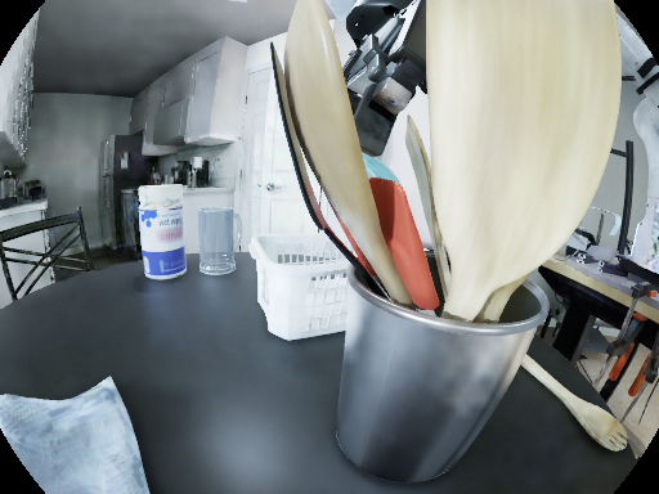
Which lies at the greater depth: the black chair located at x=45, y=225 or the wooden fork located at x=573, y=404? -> Measured from the camera, the farther of the black chair located at x=45, y=225 and the wooden fork located at x=573, y=404 is the black chair.
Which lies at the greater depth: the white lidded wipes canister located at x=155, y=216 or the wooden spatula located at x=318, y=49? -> Measured from the camera, the farther of the white lidded wipes canister located at x=155, y=216 and the wooden spatula located at x=318, y=49 is the white lidded wipes canister.
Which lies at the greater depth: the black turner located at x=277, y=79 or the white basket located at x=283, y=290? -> Measured from the camera, the farther of the black turner located at x=277, y=79 and the white basket located at x=283, y=290 is the white basket.
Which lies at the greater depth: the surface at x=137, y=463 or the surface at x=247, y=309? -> Measured from the camera, the farther of the surface at x=137, y=463 and the surface at x=247, y=309 is the surface at x=247, y=309.
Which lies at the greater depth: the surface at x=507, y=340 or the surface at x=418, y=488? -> Measured from the camera, the farther of the surface at x=507, y=340 and the surface at x=418, y=488 is the surface at x=418, y=488.
